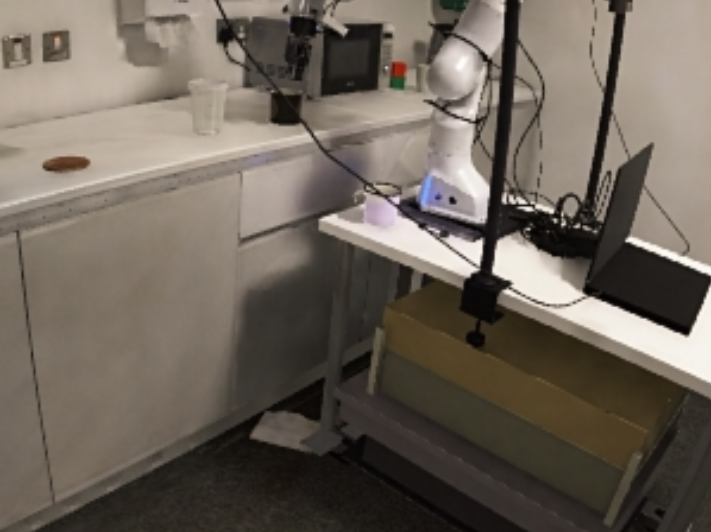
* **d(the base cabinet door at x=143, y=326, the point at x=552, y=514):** 1.03 m
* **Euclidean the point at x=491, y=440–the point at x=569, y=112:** 1.82 m
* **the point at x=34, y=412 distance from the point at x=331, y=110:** 1.26 m
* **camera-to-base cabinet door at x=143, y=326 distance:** 1.59 m
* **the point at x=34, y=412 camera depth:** 1.41 m
